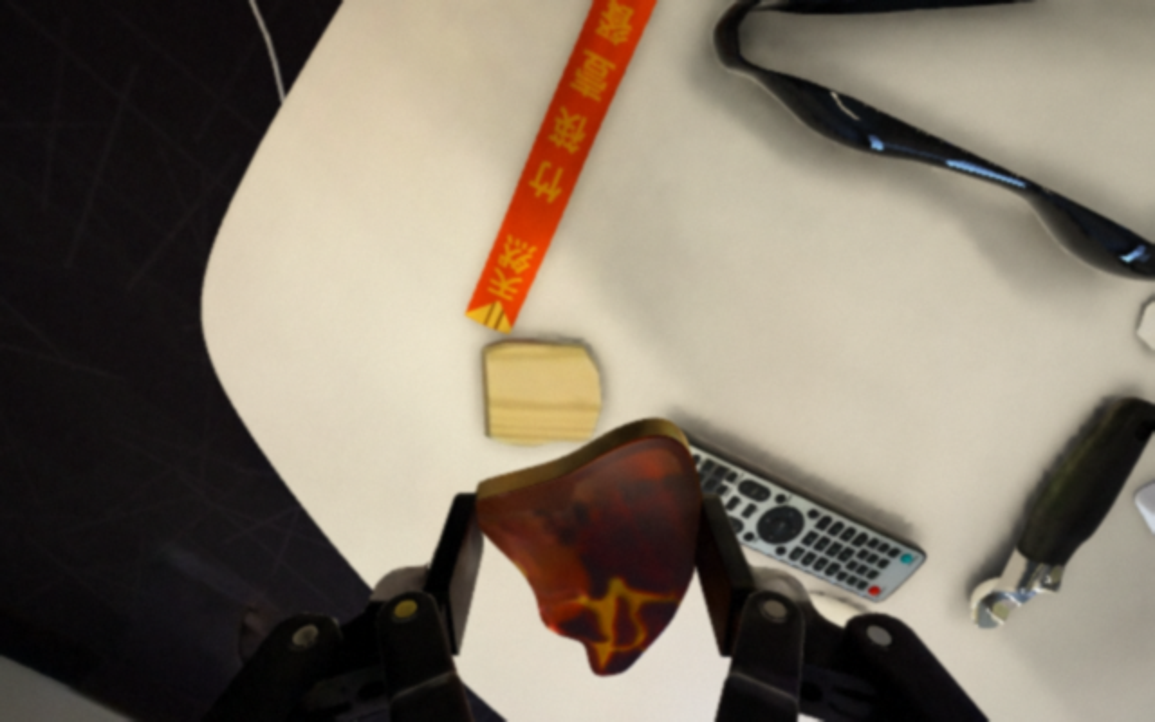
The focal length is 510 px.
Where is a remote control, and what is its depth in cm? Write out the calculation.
Location: (784, 533)
Edge pixels: (772, 557), (806, 487)
Apparent span = sqrt((806 - 772)^2 + (557 - 487)^2) = 78 px
True span ≈ 5.1 cm
Distance from the camera = focal length * true span / apparent span = 510 * 5.1 / 78 = 33.3 cm
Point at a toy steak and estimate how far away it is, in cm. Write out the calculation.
Location: (612, 547)
Edge pixels: (530, 585), (698, 519)
Apparent span = sqrt((698 - 530)^2 + (585 - 519)^2) = 180 px
True span ≈ 5.5 cm
Distance from the camera = focal length * true span / apparent span = 510 * 5.5 / 180 = 15.6 cm
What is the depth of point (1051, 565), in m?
0.33
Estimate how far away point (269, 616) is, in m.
1.38
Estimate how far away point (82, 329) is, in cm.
106.7
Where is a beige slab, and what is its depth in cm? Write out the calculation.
Location: (515, 401)
Edge pixels: (481, 393), (600, 389)
Apparent span = sqrt((600 - 481)^2 + (393 - 389)^2) = 119 px
True span ≈ 6.9 cm
Distance from the camera = focal length * true span / apparent span = 510 * 6.9 / 119 = 29.6 cm
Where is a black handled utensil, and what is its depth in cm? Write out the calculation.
Location: (993, 600)
Edge pixels: (992, 627), (1145, 400)
Apparent span = sqrt((1145 - 992)^2 + (627 - 400)^2) = 274 px
True span ≈ 18.5 cm
Distance from the camera = focal length * true span / apparent span = 510 * 18.5 / 274 = 34.4 cm
